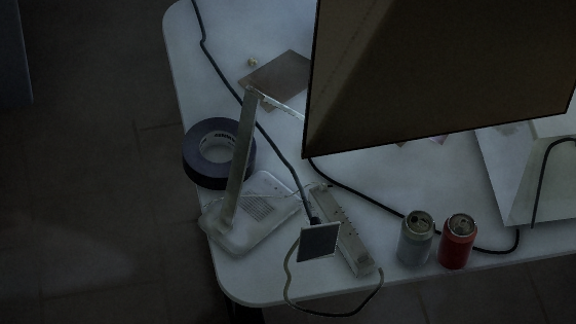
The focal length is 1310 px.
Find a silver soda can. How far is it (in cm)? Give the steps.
Position in the image: (415, 243)
Edges: (399, 234), (432, 243)
Apparent span = √((432 − 399)² + (243 − 234)²) = 34 px
Physical span ≈ 6.5 cm
Distance from the camera = focal length × physical span / apparent span = 1310 × 6.5 / 34 = 250.4 cm
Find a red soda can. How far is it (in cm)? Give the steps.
Position in the image: (449, 248)
Edges: (440, 235), (473, 246)
Apparent span = √((473 − 440)² + (246 − 235)²) = 35 px
Physical span ≈ 6.8 cm
Distance from the camera = focal length × physical span / apparent span = 1310 × 6.8 / 35 = 254.5 cm
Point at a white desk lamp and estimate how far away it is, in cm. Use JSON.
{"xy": [240, 229], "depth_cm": 259.1}
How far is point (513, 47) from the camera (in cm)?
201.6
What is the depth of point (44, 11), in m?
3.858
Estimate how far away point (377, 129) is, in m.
2.105
